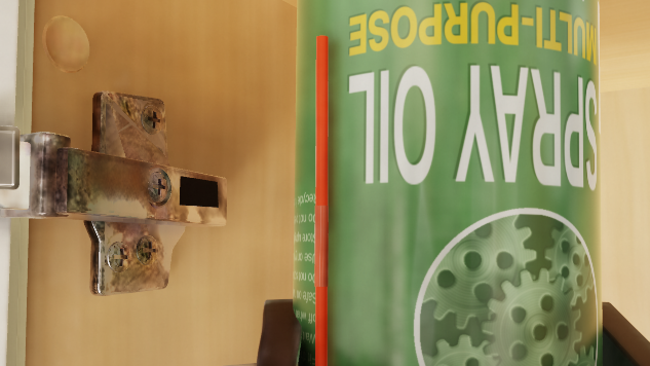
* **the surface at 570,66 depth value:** 13.4 centimetres
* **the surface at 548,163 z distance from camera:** 12.9 centimetres
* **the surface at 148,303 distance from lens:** 18.1 centimetres
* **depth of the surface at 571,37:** 13.5 centimetres
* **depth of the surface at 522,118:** 12.8 centimetres
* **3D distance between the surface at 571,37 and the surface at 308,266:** 6.5 centimetres
